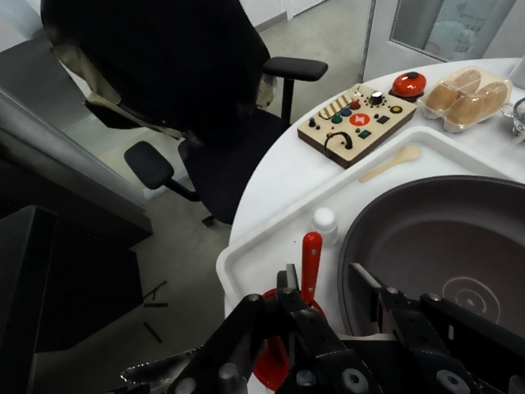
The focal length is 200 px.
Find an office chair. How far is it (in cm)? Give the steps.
Position in the image: (191, 47)
Opposite edges: (106, 126), (241, 1)
Apparent size = √((241 − 106)² + (126 − 1)²) = 184 px
Real size ≈ 66.9 cm
Distance = focal length × real size ÷ apparent size = 200 × 66.9 ÷ 184 = 72.7 cm
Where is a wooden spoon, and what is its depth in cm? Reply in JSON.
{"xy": [403, 156], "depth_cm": 37.3}
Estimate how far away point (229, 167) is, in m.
0.848
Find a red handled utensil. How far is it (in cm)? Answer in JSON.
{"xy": [314, 253], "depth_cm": 17.3}
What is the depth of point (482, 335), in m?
0.079
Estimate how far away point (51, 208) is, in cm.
89.5
